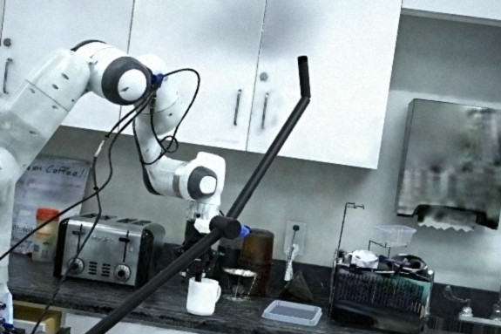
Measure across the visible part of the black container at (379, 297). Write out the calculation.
True span: about 26.0 cm
Edge pixels: (333, 290), (425, 305)
Span in the image = sqrt((425 - 333)^2 + (305 - 290)^2) = 93 px
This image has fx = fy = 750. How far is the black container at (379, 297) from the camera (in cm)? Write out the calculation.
Depth = focal length * true span / span in the image = 750 * 26.0 / 93 = 209.7 cm
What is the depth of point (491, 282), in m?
2.566
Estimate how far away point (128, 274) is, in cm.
220.5
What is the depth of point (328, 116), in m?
2.241
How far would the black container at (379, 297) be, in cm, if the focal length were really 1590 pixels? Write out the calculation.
Depth = focal length * true span / span in the image = 1590 * 26.0 / 93 = 444.5 cm
